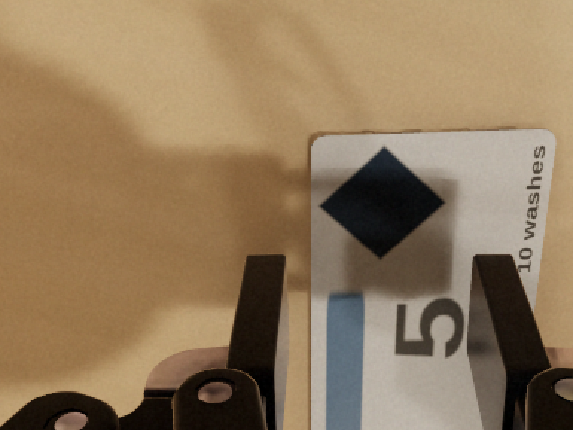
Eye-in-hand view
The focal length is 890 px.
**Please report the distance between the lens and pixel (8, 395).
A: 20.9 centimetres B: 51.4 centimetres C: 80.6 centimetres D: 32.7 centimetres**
A

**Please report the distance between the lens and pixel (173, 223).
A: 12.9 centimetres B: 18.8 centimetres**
B

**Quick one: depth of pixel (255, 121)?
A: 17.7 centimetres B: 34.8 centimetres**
A

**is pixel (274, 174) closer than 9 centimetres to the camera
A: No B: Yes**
A

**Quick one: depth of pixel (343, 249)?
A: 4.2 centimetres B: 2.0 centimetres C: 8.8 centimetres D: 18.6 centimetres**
D

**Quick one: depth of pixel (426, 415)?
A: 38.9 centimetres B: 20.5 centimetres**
B

